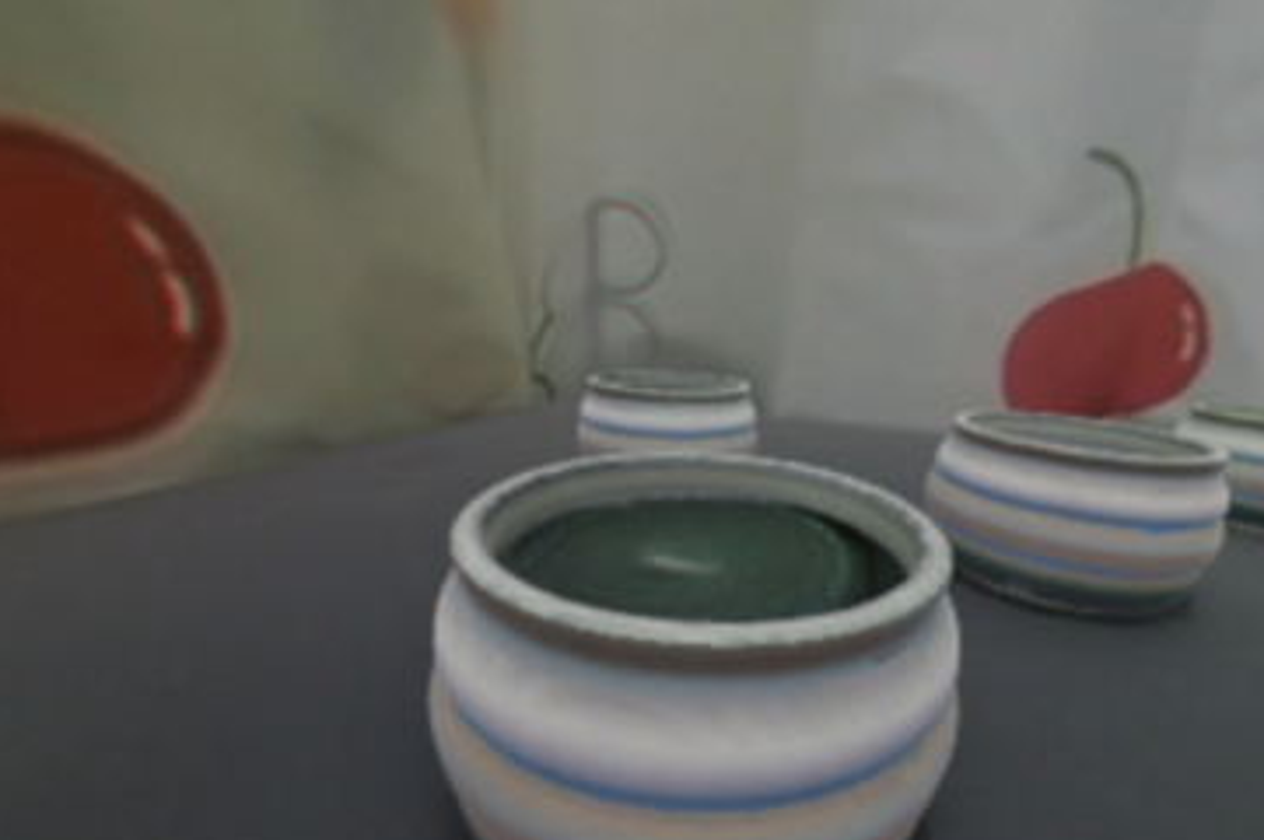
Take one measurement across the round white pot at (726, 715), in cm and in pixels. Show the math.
Actual size ≈ 5.0 cm
Edge pixels: (430, 705), (955, 705)
Size in pixels = 955 - 430 = 525 px
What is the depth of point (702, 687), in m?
0.04
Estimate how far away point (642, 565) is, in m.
0.07
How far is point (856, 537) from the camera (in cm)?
7.7
